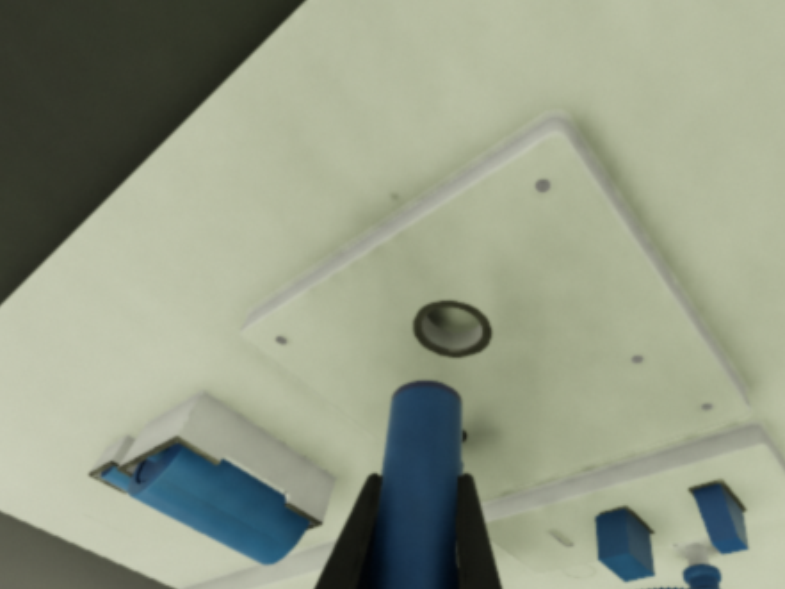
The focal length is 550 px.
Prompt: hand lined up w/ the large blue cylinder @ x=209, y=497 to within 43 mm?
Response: No

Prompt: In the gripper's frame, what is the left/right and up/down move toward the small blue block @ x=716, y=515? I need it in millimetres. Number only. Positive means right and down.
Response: [92, 61]

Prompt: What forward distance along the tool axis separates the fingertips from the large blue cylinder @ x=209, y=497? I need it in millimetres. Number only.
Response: 58

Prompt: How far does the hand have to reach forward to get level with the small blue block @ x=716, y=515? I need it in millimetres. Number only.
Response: 53

